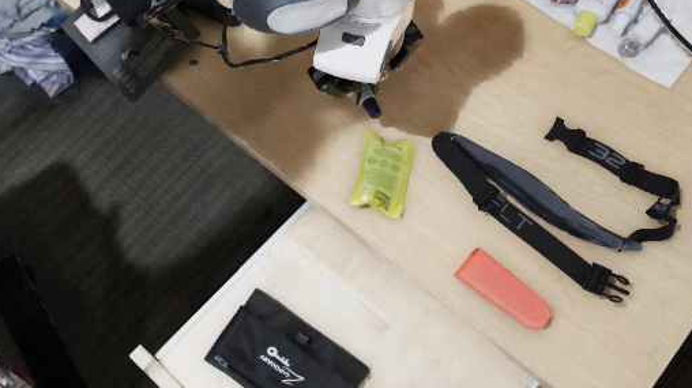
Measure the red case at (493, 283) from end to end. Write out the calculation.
Real span ≈ 10.7 cm
Endpoints: (464, 260), (544, 323)
Span in pixels = sqrt((544 - 464)^2 + (323 - 260)^2) = 102 px
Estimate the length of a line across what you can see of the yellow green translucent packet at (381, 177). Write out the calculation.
Real span ≈ 8.4 cm
Endpoints: (375, 208), (390, 141)
Span in pixels = sqrt((390 - 375)^2 + (208 - 141)^2) = 69 px
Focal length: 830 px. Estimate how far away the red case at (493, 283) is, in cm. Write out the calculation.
Distance from the camera = focal length * real span / span in pixels = 830 * 10.7 / 102 = 87.1 cm
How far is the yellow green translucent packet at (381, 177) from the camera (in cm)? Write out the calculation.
Distance from the camera = focal length * real span / span in pixels = 830 * 8.4 / 69 = 101.0 cm
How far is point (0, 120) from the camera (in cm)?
190.5
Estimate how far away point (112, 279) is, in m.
1.736
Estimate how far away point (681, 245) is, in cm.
92.5
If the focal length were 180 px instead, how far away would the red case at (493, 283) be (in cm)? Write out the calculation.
Distance from the camera = focal length * real span / span in pixels = 180 * 10.7 / 102 = 18.9 cm
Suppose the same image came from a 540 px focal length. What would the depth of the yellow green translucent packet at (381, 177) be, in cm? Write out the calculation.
Distance from the camera = focal length * real span / span in pixels = 540 * 8.4 / 69 = 65.7 cm
